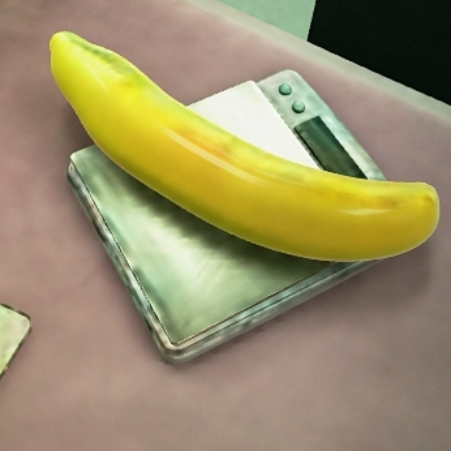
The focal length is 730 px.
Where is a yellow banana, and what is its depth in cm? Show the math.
Pixel: (159, 157)
Edge pixels: (63, 96), (416, 246)
Span in pixels = √((416 − 63)² + (246 − 96)²) = 384 px
Actual span ≈ 15.7 cm
Depth = focal length × actual span ÷ span in pixels = 730 × 15.7 ÷ 384 = 29.8 cm
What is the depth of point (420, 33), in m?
0.514
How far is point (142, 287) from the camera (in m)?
0.290
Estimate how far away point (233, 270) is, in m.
0.296
